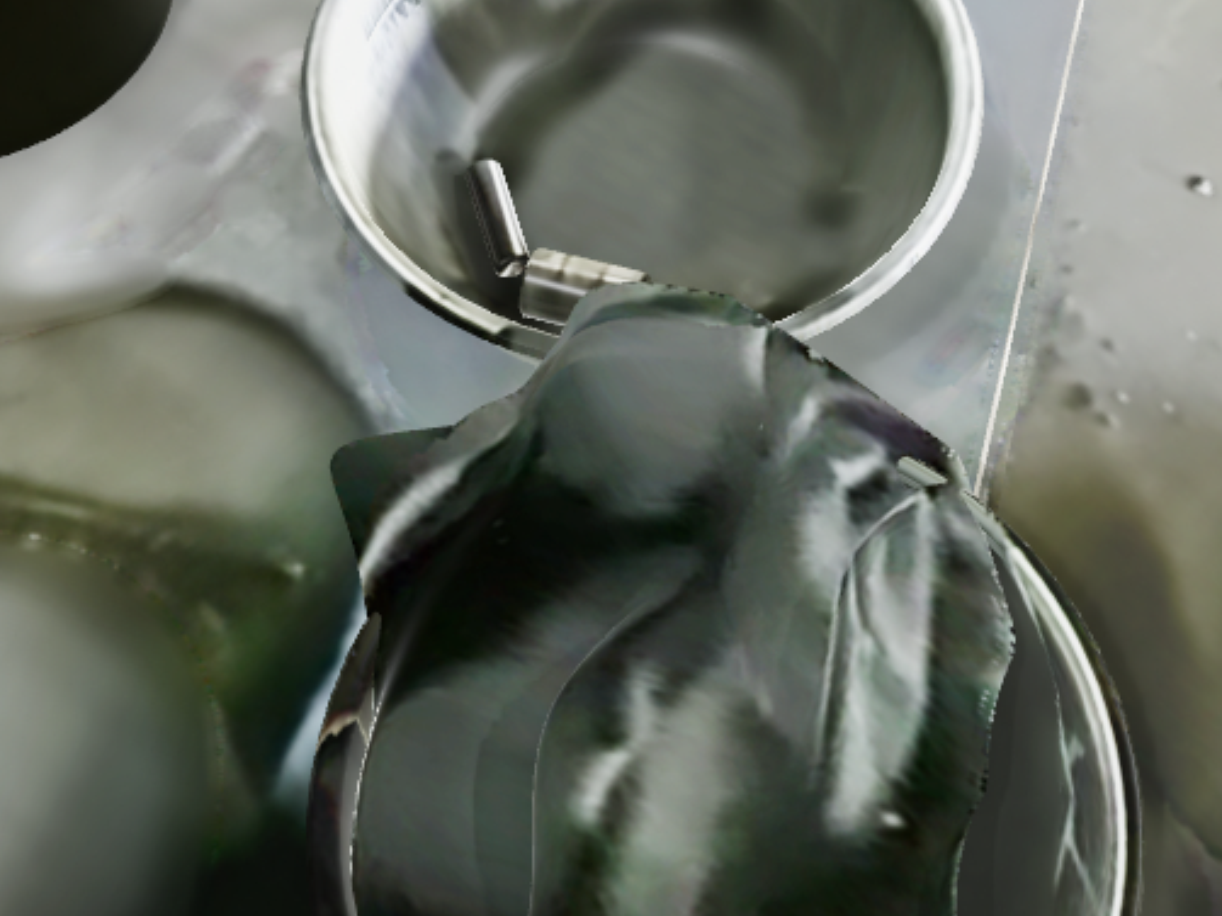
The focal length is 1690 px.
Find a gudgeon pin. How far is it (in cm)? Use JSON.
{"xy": [491, 181], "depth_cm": 59.6}
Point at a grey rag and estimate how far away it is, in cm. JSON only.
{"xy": [788, 688], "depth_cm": 44.6}
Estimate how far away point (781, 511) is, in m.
0.468
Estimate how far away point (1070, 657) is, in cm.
45.7
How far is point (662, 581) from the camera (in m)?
0.462
